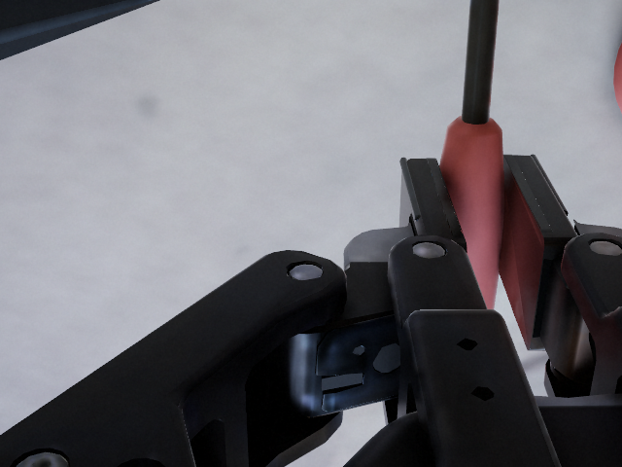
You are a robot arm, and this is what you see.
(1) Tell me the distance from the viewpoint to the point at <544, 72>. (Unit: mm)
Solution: 241
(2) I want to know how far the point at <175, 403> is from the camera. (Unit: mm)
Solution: 97
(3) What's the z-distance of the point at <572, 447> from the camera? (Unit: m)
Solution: 0.094
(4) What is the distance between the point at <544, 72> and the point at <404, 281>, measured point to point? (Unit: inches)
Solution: 5.6
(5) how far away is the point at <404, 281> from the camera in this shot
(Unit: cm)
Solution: 12.0
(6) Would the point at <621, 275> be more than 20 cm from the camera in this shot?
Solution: no
